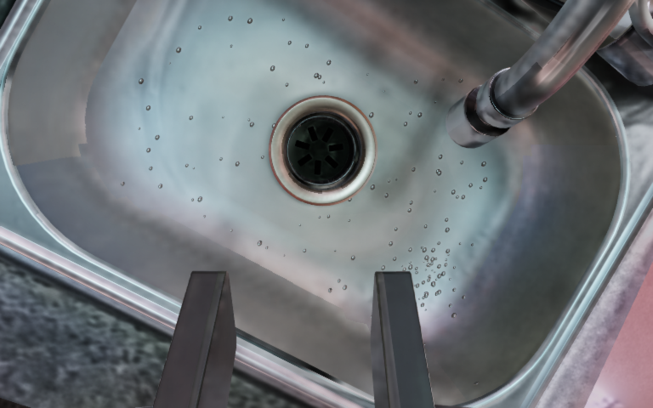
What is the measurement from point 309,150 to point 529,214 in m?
0.241

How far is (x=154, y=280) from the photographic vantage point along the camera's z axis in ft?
1.548

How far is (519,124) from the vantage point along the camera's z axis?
622 millimetres

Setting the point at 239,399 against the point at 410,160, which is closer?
the point at 239,399

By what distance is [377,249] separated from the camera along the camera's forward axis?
25.44 inches

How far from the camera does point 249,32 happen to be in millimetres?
600

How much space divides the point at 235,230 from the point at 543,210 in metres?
0.312

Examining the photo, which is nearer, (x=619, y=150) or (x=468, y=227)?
(x=619, y=150)

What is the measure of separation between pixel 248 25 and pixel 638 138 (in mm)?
369

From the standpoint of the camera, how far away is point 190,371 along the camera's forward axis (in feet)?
0.303

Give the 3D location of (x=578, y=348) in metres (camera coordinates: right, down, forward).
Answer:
(0.215, 0.124, 0.516)

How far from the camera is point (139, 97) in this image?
1.920ft

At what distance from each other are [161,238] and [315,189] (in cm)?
16.4

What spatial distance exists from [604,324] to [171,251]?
0.391 metres

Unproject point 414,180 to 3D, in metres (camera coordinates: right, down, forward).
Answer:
(0.094, -0.025, 0.644)

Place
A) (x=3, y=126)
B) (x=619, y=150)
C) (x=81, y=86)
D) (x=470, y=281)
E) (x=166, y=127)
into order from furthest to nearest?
1. (x=470, y=281)
2. (x=166, y=127)
3. (x=81, y=86)
4. (x=619, y=150)
5. (x=3, y=126)

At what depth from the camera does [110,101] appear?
0.574m

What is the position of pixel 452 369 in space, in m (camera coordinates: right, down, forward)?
(0.118, 0.154, 0.565)

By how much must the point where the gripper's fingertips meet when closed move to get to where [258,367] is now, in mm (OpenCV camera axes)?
(-48, 108, 353)

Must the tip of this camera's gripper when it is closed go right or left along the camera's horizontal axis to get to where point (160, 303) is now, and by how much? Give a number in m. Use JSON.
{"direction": "left", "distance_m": 0.121}

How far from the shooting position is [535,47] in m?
0.224

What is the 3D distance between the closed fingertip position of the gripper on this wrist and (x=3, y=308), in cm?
40.2

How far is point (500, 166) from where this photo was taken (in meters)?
0.640

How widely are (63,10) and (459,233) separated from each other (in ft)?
1.408

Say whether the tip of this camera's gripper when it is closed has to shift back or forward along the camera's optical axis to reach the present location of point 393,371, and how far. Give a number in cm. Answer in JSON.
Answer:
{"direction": "back", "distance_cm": 2.6}

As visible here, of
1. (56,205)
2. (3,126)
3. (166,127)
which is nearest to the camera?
(3,126)
